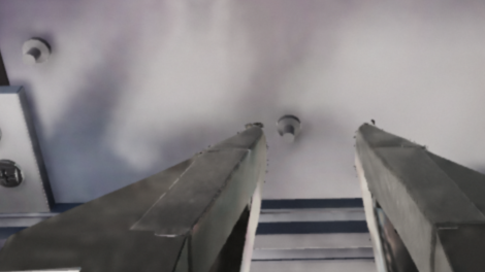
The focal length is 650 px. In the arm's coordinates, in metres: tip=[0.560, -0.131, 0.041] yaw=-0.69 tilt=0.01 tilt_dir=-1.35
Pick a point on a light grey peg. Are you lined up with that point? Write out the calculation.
Light grey peg: pixel (41, 49)
Going straight down, the gripper lands at: (309, 57)
Gap right in the picture ≈ -0.084 m
Gap up in the picture ≈ 0.004 m
Picture right, in the arm's axes = (cos(yaw), sin(yaw)) = (cos(-0.69), sin(-0.69)) = (0.771, -0.637)
Picture up, in the arm's axes = (-sin(yaw), cos(yaw)) = (0.637, 0.771)
Move = gap right × picture right + gap up × picture up = -0.084 × (0.771, -0.637) + 0.004 × (0.637, 0.771) = (-0.062, 0.057) m
New position = tip + move = (0.560, -0.131) + (-0.062, 0.057) = (0.498, -0.074) m
Distance to move = √((-0.062)² + 0.057²) = 0.084 m
Lined up (within 0.02 m)? 0.084 ≥ 0.02, so no
